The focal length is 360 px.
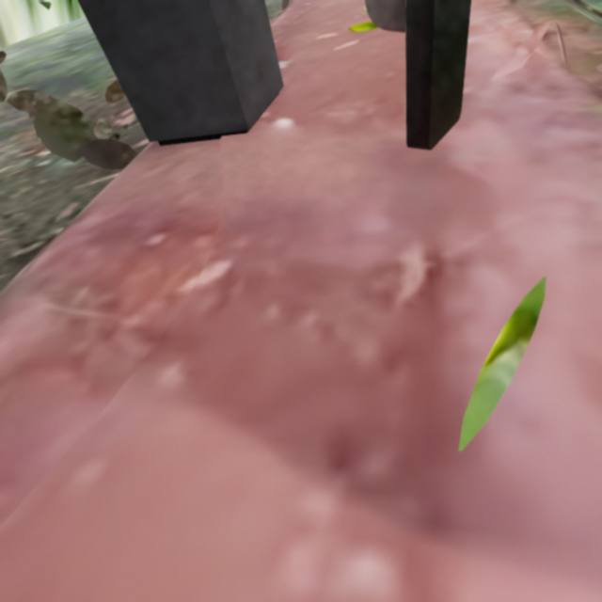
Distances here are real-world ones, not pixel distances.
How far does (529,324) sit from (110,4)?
0.425m

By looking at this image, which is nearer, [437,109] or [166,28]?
[437,109]

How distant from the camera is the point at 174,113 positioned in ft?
1.286

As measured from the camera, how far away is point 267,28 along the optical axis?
415 millimetres

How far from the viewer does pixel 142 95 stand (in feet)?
1.267

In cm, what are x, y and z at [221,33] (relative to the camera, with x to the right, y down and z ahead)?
(-7.2, -24.1, 32.8)

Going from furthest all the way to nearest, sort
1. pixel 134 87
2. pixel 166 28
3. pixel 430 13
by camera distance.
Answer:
pixel 134 87, pixel 166 28, pixel 430 13

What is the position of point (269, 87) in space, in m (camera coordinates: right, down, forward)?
(-0.037, -0.251, 0.427)

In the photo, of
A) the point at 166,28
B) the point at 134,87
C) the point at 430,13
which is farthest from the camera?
the point at 134,87

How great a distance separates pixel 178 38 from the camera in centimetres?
33.6

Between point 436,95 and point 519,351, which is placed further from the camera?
point 519,351

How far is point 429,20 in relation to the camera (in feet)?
0.263

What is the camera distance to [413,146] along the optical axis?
10.3cm

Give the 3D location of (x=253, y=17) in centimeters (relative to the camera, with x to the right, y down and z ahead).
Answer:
(-5.0, -29.8, 38.3)

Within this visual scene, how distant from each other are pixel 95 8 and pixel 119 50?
1.33 inches

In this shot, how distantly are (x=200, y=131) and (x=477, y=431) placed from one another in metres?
0.397

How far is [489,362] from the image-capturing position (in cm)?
14.1

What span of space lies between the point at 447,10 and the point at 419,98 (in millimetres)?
18

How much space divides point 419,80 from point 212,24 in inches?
12.50

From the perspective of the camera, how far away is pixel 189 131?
40.3cm

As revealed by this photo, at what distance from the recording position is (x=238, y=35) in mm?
356

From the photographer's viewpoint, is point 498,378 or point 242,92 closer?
point 498,378

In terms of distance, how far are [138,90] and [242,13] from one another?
0.431ft
